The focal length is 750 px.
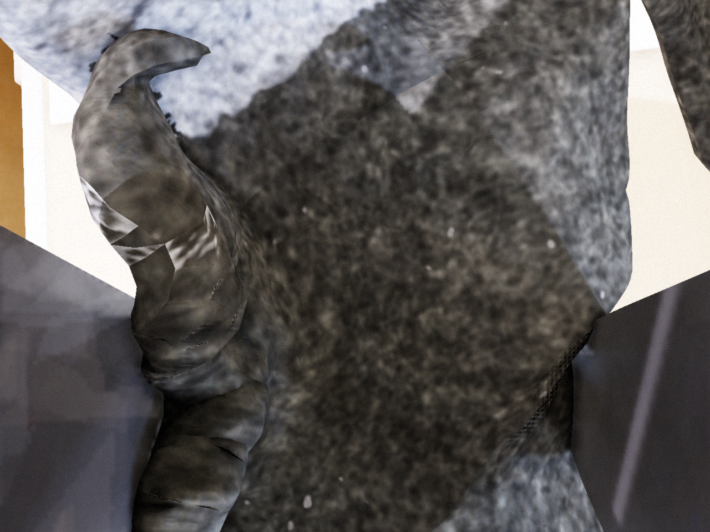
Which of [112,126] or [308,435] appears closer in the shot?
[112,126]

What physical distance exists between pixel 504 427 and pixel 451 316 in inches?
0.52

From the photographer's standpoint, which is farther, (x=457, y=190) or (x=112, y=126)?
(x=457, y=190)

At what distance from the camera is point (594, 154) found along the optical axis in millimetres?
85

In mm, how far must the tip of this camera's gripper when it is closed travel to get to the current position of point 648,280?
173

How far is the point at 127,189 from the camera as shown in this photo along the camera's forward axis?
0.06m

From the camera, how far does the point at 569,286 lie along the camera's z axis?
81 mm

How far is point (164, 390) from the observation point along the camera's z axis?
7.4 cm

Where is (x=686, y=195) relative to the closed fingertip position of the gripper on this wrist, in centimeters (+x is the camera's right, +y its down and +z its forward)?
(10.5, -3.6, 14.9)

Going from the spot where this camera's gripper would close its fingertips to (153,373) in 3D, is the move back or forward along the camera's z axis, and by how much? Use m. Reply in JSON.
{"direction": "back", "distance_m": 0.029}

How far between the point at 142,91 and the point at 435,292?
0.122 feet

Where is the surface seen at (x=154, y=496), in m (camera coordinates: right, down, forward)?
(-0.018, 0.021, 0.068)

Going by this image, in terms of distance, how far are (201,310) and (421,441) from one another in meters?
0.03

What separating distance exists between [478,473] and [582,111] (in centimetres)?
4.2

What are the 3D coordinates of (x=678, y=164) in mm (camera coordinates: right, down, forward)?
(105, -33, 245)

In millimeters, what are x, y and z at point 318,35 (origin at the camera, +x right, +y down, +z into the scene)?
(-4, -26, 84)

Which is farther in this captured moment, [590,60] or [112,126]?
[590,60]

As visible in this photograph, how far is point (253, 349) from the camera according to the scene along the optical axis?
8.0cm

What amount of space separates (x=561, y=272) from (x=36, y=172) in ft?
0.78

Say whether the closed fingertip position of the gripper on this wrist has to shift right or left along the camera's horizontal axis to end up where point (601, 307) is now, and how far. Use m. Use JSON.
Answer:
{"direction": "right", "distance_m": 0.024}

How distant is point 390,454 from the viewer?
0.08m

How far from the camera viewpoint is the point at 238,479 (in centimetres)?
7.2

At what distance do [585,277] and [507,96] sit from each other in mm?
21

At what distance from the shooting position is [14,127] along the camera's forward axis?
0.45 meters

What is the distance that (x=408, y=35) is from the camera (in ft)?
0.28
